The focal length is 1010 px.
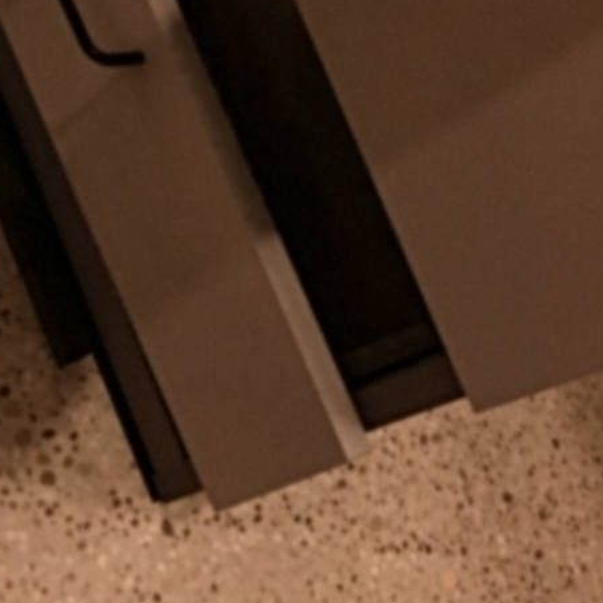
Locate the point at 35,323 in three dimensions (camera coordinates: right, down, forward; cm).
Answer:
(-17.8, 1.5, 67.7)

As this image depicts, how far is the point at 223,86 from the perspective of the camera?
661 mm

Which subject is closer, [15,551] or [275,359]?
[275,359]

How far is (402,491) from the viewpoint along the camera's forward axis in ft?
2.689

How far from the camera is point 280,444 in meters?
0.542

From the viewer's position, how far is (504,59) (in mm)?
383

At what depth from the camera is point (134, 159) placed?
57.4 centimetres

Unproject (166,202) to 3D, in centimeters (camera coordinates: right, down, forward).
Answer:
(-7.5, -5.5, 56.2)

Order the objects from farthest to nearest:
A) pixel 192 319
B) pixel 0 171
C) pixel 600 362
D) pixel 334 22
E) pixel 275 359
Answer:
pixel 0 171 → pixel 192 319 → pixel 275 359 → pixel 334 22 → pixel 600 362

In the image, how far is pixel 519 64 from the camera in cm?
37.9

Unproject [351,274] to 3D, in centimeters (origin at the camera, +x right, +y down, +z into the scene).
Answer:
(3.4, -1.8, 67.4)

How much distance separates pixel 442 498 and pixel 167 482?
27.4 centimetres

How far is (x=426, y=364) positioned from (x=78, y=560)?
11.50 inches

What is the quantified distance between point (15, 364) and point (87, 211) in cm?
11.7

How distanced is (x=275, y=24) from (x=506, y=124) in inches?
14.07

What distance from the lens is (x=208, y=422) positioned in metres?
0.586

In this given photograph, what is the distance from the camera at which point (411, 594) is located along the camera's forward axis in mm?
790

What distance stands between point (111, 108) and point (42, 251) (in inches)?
5.52

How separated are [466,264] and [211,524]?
35.9cm

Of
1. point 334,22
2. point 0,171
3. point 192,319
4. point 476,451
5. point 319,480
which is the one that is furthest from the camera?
point 476,451

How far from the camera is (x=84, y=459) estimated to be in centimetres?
66.6

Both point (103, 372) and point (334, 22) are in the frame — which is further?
point (103, 372)

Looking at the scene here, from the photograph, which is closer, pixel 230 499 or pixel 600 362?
pixel 600 362
